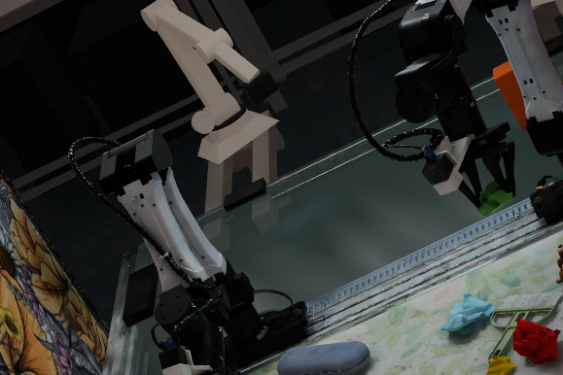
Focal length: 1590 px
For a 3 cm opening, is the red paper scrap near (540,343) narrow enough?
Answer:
nope
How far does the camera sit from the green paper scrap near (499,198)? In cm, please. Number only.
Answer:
218
